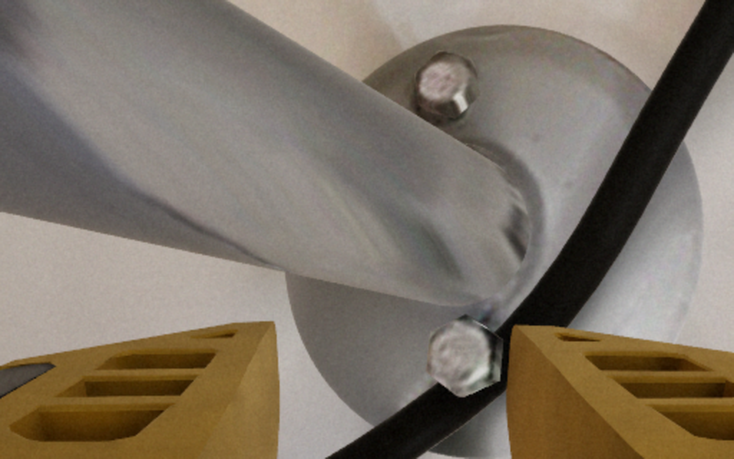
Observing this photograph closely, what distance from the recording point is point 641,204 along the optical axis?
13.0 centimetres

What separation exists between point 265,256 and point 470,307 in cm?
5.6

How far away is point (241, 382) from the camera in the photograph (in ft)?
0.259

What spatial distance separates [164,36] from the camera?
0.223ft

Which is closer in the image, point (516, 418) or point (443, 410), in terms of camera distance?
point (516, 418)

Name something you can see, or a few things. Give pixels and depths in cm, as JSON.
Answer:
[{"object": "silver bolt", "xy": [465, 363], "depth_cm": 12.4}]

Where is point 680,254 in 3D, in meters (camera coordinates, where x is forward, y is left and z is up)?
(0.132, -0.048, -0.004)

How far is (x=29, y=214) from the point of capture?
0.234ft

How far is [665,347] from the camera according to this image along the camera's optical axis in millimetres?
97

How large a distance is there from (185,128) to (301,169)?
0.017m

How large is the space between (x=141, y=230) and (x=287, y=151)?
0.051 feet

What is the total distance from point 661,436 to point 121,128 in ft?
0.150

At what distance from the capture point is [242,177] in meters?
0.079

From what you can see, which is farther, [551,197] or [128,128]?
[551,197]

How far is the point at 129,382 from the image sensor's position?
0.082 metres

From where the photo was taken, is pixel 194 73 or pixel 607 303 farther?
pixel 607 303

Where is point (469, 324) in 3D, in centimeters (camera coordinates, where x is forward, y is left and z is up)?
(12.5, -1.5, -1.4)

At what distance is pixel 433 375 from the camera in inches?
4.94
